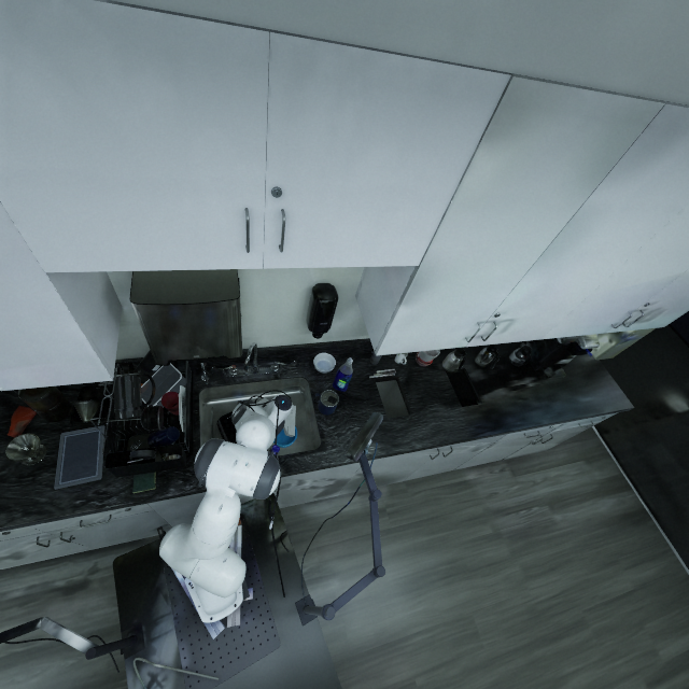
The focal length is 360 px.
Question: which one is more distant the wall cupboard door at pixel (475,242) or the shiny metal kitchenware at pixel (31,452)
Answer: shiny metal kitchenware

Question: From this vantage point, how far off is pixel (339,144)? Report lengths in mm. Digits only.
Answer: 725

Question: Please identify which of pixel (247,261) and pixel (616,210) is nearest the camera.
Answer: pixel (247,261)

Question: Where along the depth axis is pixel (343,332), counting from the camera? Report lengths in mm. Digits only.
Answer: 1869

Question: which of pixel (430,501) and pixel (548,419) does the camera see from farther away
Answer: pixel (430,501)

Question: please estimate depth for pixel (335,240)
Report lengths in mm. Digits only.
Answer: 927

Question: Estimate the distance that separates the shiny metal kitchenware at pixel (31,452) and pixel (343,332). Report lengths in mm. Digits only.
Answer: 1397

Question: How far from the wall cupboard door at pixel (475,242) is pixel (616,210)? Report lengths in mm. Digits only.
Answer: 455

